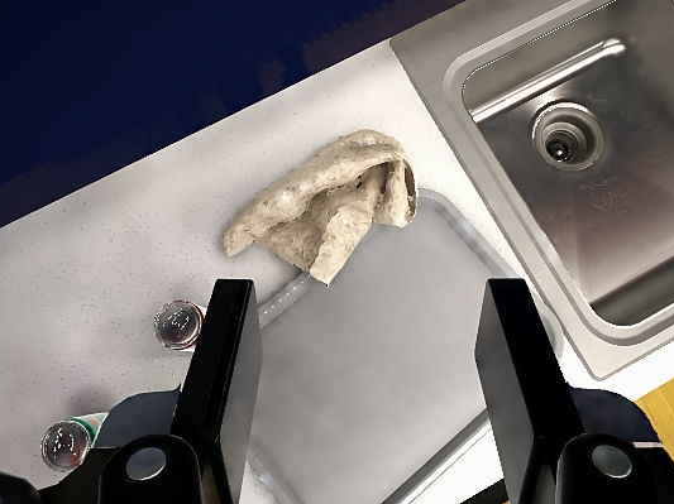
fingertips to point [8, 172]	0.085 m
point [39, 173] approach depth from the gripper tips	0.025 m
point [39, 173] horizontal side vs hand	left
